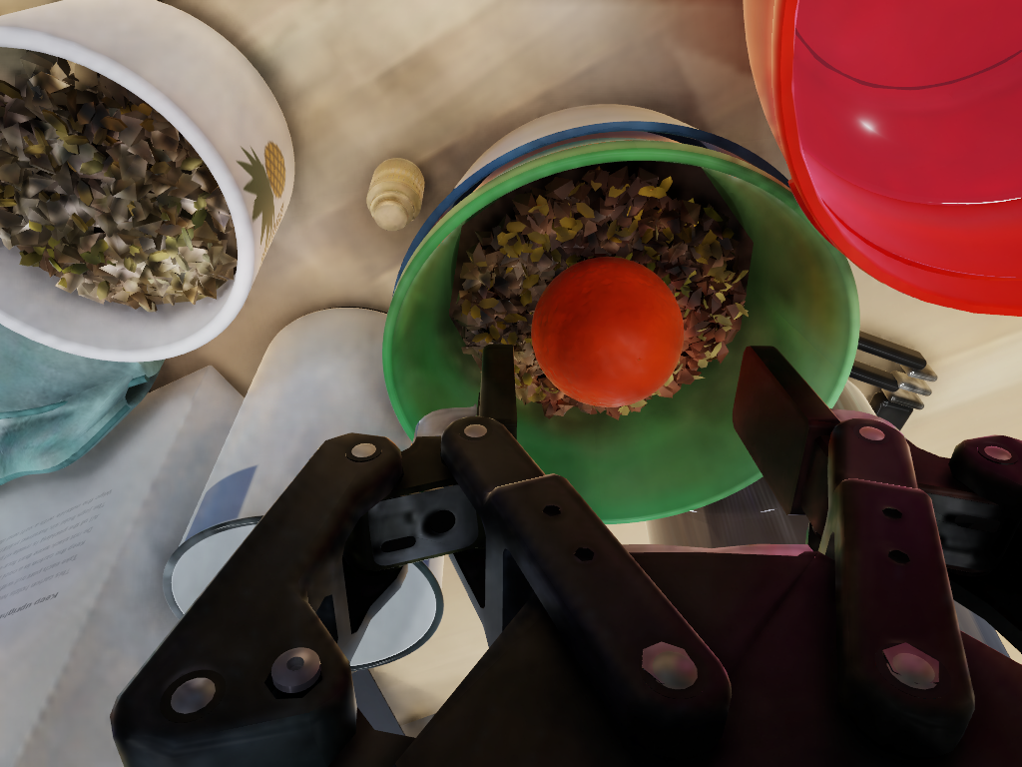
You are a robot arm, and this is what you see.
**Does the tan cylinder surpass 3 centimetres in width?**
No

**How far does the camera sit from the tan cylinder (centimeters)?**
20 centimetres

